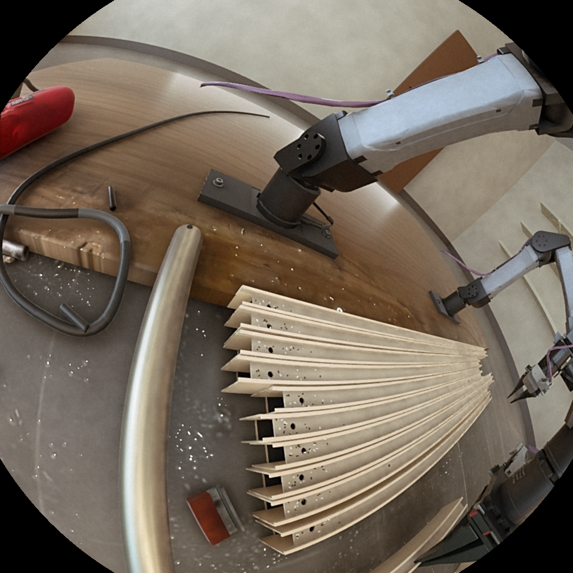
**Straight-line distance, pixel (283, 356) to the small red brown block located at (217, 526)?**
about 5.4 inches

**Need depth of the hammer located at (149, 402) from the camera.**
about 3.5 inches

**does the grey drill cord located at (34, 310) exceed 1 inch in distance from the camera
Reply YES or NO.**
YES

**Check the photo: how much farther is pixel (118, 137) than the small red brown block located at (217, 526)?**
about 5.0 inches

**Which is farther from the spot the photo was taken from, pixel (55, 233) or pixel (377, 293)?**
pixel (377, 293)

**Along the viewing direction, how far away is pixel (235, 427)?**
about 5.9 inches

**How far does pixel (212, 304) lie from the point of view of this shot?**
about 8.0 inches

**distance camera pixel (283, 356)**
about 6.6 inches

